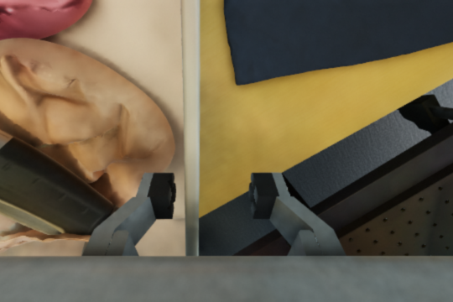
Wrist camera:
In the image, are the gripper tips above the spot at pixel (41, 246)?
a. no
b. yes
b. yes
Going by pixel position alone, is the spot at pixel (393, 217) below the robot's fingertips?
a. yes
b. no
a. yes
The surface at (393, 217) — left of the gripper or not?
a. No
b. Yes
a. No
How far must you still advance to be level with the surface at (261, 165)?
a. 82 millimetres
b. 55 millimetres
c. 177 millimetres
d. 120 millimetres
d. 120 millimetres
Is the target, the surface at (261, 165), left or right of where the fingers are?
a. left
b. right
b. right
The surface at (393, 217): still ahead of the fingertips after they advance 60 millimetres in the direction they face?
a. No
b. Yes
b. Yes
